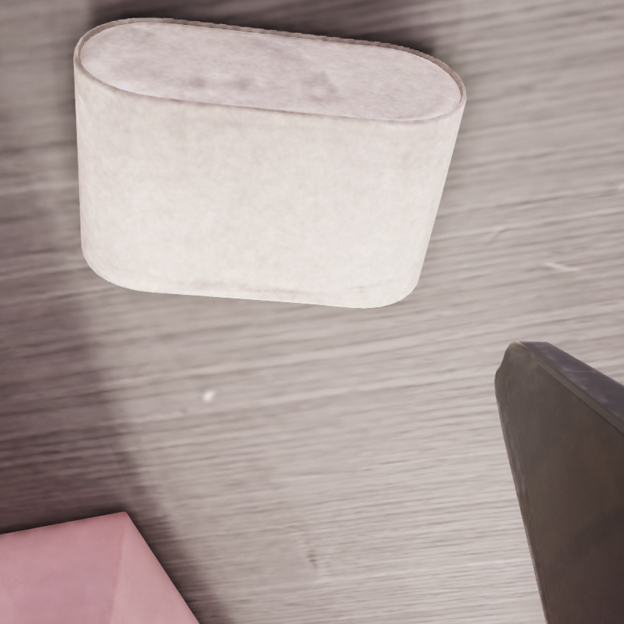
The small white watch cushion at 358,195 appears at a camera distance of 17.9 centimetres.
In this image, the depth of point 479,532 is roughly 29.7 centimetres.
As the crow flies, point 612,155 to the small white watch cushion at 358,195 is 6.6 centimetres.
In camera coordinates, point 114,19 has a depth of 19.0 centimetres.
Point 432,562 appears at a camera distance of 30.6 centimetres.
